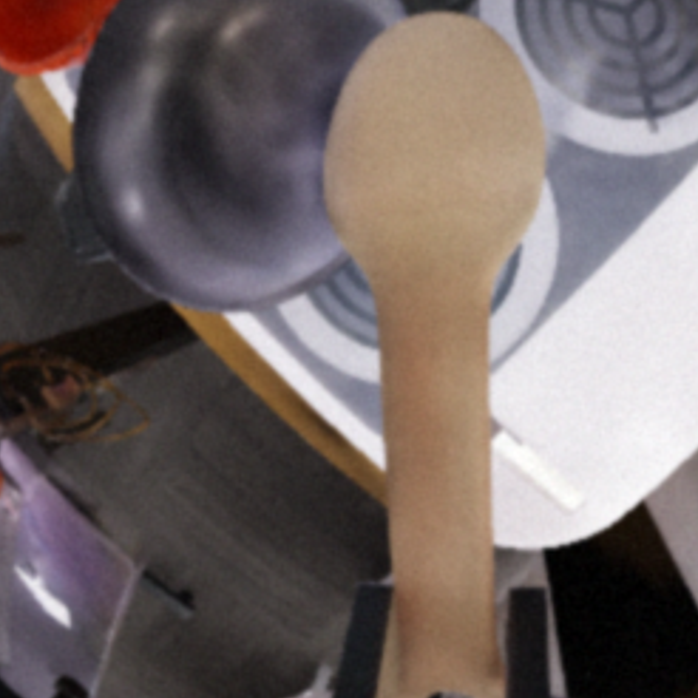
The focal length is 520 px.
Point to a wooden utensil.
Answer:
(407,183)

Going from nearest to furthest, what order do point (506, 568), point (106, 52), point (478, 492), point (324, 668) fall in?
point (478, 492) < point (106, 52) < point (506, 568) < point (324, 668)

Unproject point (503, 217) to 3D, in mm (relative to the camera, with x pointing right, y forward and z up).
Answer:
(26, 82, 22)

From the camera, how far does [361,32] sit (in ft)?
0.561

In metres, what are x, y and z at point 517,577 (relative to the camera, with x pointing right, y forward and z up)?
(0.250, 0.763, -0.383)

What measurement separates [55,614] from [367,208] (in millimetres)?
611

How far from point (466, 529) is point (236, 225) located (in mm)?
158

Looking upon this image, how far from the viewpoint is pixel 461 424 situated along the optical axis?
0.279 feet

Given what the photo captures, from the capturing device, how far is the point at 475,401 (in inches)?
3.31

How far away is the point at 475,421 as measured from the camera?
0.084m

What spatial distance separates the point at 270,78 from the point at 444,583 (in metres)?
0.184

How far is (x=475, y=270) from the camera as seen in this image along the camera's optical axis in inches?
3.29

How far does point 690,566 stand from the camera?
1.479 feet

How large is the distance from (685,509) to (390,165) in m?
0.630

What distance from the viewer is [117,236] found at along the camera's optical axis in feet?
0.537

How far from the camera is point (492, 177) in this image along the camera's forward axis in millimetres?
83

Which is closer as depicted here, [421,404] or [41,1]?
[421,404]

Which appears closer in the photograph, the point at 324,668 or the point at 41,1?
the point at 41,1
